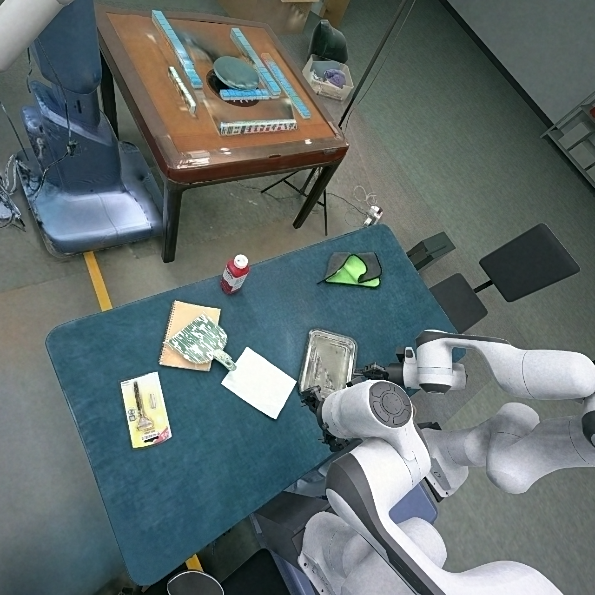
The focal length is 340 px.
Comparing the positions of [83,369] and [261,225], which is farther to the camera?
[261,225]

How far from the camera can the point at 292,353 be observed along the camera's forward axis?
1.176 metres

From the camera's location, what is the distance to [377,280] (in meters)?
1.458

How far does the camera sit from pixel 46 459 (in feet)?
4.584

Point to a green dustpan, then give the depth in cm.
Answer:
(201, 347), 102.8 cm

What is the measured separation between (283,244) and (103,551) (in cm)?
181.4

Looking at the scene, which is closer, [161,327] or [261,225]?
[161,327]

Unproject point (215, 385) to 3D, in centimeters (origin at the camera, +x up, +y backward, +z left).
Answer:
(-27.0, -103.8, 25.2)

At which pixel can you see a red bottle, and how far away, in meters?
(229, 286), 1.124 meters

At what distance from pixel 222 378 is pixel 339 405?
560mm

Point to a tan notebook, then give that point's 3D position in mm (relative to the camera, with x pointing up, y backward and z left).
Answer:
(181, 309), at (-38, -1082, 373)

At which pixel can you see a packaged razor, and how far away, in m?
(140, 426), 0.908 m

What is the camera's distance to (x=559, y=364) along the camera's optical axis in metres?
0.696

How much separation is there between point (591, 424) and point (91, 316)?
4.047 feet

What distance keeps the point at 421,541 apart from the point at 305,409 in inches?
19.52

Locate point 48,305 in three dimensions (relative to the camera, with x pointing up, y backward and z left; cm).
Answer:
(-3.9, -163.3, 120.8)

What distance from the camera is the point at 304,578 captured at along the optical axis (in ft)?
4.263

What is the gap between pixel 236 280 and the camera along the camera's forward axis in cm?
108.3

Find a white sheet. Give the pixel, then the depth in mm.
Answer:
[256,385], 1082 mm

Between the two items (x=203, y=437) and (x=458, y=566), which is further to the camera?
(x=458, y=566)

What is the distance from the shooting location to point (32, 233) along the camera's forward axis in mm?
1743

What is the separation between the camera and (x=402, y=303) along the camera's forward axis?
57.73 inches
